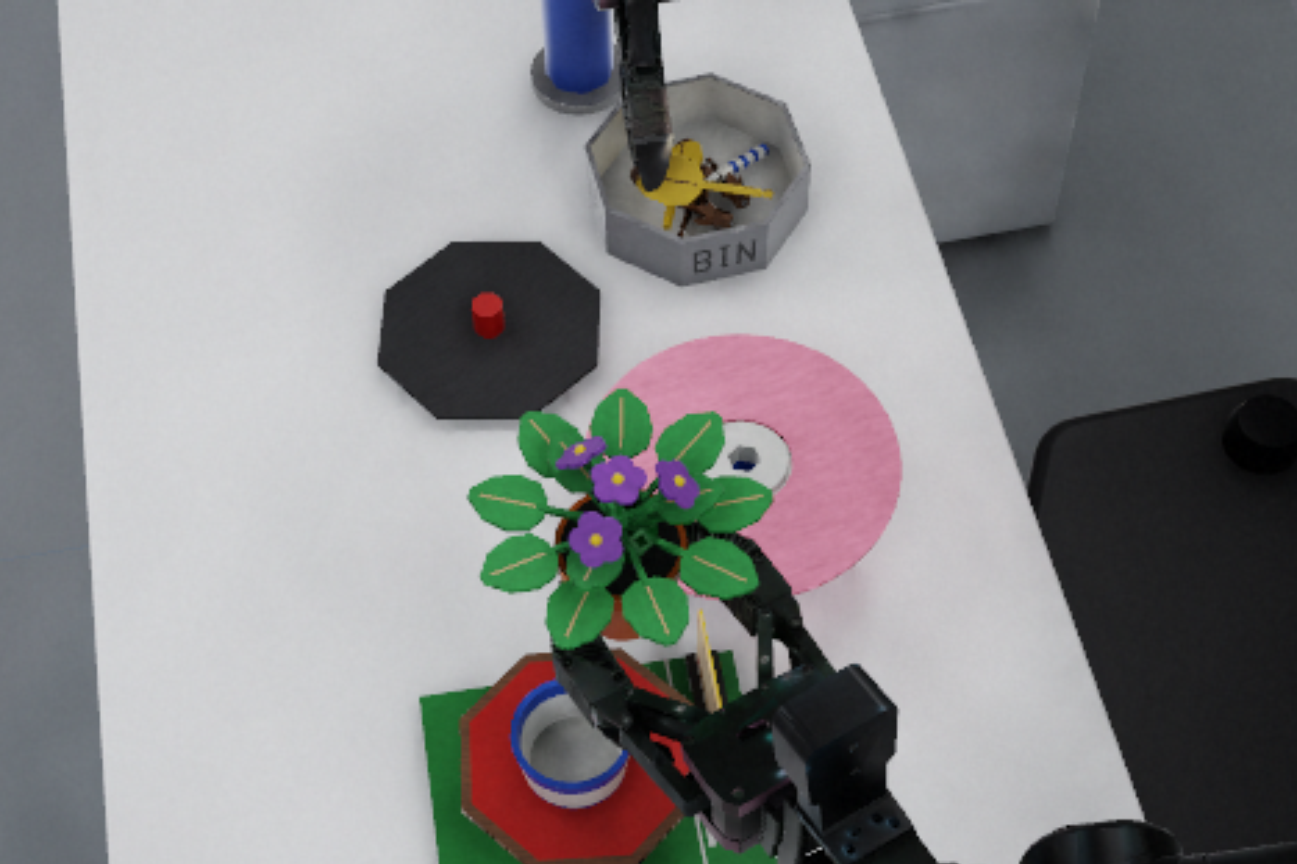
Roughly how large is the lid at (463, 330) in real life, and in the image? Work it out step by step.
Actual size ≈ 15.1 cm
Edge pixels: (380, 330), (599, 330)
Apparent size = 599 − 380 = 219 px
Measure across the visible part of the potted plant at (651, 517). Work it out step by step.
Actual size ≈ 13.7 cm
Edge pixels: (489, 522), (763, 514)
Apparent size = √((763 − 489)² + (522 − 514)²) = 274 px
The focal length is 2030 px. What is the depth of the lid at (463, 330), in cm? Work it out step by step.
Distance = focal length × actual size ÷ apparent size = 2030 × 15.1 ÷ 219 = 140.0 cm
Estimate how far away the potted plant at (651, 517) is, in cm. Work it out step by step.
Distance = focal length × actual size ÷ apparent size = 2030 × 13.7 ÷ 274 = 101.5 cm
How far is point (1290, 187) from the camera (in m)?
2.395
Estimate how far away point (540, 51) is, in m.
1.521
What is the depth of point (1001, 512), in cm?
129.1
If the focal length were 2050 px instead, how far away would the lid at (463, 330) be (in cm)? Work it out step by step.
Distance = focal length × actual size ÷ apparent size = 2050 × 15.1 ÷ 219 = 141.3 cm
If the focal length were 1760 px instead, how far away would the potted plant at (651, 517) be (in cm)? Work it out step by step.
Distance = focal length × actual size ÷ apparent size = 1760 × 13.7 ÷ 274 = 88.0 cm
